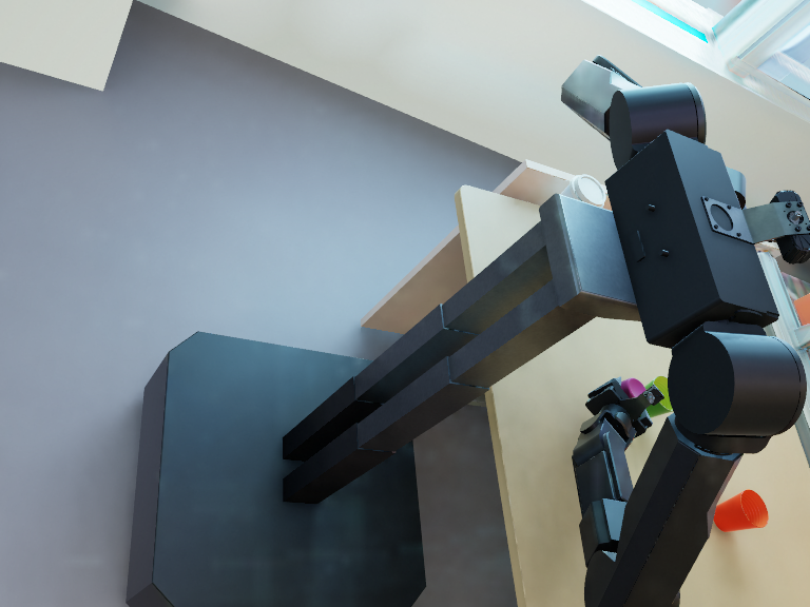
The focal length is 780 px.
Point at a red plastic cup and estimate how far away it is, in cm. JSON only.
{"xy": [729, 517], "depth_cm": 155.8}
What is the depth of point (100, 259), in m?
1.99
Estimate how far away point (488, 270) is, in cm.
115.5
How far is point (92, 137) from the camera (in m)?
2.15
